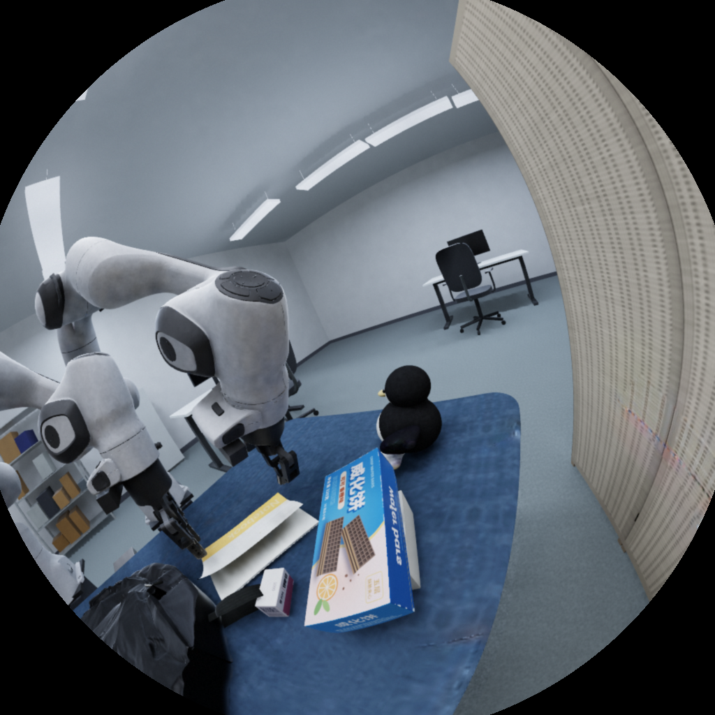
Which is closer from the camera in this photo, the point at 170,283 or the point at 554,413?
the point at 170,283

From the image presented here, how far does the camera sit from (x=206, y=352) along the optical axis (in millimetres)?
241

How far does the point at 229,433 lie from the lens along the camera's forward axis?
0.878 ft

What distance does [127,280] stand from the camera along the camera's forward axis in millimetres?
281

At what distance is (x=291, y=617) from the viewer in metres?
0.201

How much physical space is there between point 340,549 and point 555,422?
148.9cm

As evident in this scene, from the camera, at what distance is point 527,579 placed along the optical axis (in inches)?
21.03

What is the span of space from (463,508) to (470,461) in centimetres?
9.1

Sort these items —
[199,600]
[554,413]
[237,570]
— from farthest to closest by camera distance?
[554,413]
[237,570]
[199,600]

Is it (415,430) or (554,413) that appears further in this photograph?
(554,413)

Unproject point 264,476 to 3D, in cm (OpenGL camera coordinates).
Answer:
(-22.4, -28.6, -56.0)

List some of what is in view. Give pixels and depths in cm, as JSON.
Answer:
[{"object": "blue cookie box", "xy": [366, 494], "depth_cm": 26.0}, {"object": "white rectangular block", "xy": [405, 514], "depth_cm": 27.1}]

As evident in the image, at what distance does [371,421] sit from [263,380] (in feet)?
1.310

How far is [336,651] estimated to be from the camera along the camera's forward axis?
14.7cm

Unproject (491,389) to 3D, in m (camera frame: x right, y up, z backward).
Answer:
(1.014, -0.240, -1.797)

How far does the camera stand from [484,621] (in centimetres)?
13.4

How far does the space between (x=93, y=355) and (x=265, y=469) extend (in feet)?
1.581

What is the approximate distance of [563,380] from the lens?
141.8cm
